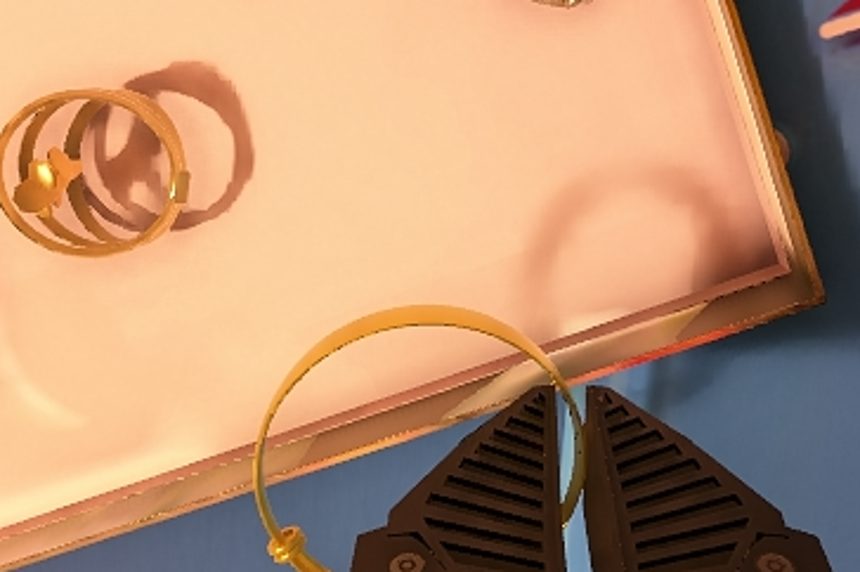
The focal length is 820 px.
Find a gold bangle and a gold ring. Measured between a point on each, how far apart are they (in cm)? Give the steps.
Gold bangle: pixel (291, 551), depth ≈ 14.9 cm
Gold ring: pixel (57, 166), depth ≈ 19.1 cm
Difference across the image ≈ 9.9 cm
Depth difference = 19.1 - 14.9 = 4.2 cm
Straight-line distance = √(difference across the image² + depth difference²) = √(9.9² + 4.2²) = 10.8 cm
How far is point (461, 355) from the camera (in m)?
0.22
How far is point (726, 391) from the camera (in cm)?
21.7
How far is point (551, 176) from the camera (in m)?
0.21
